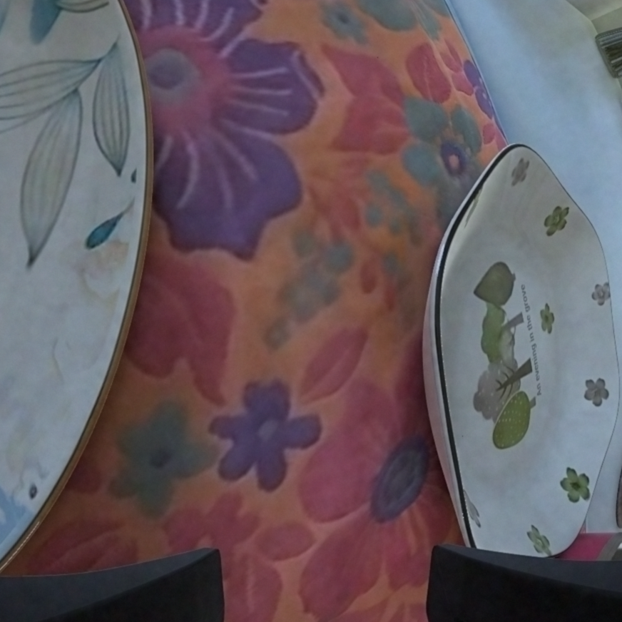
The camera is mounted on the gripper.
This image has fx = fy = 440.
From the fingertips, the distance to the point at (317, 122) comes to 5.6 inches.
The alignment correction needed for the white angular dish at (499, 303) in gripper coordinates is 3.6 inches to the right and 2.1 inches up.
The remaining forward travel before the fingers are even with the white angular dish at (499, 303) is 5.4 inches.
